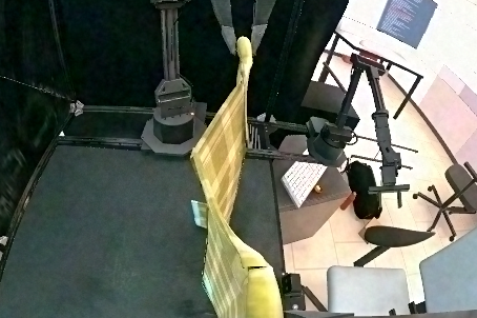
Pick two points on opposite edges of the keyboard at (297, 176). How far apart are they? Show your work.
Actual size ≈ 13.7 cm
Edge pixels: (288, 170), (313, 188)
Size in pixels = √((313 − 288)² + (188 − 170)²) = 31 px
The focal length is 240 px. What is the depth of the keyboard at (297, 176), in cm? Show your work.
Depth = focal length × actual size / size in pixels = 240 × 13.7 / 31 = 106.1 cm
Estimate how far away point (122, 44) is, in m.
0.634
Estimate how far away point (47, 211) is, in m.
0.545
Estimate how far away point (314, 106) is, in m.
1.838
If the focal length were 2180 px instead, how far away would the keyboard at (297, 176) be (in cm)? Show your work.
Depth = focal length × actual size / size in pixels = 2180 × 13.7 / 31 = 963.4 cm
